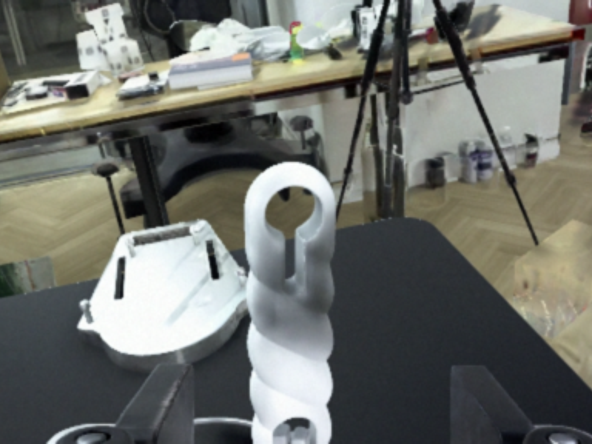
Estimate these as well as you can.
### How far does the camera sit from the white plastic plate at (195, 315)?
The white plastic plate at (195, 315) sits about 65.7 cm away.

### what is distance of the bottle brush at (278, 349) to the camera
It's about 15.4 cm away.

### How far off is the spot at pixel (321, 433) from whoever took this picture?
It's roughly 16.6 cm from the lens.

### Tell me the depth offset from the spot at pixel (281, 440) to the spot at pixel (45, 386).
44.6 cm more distance.

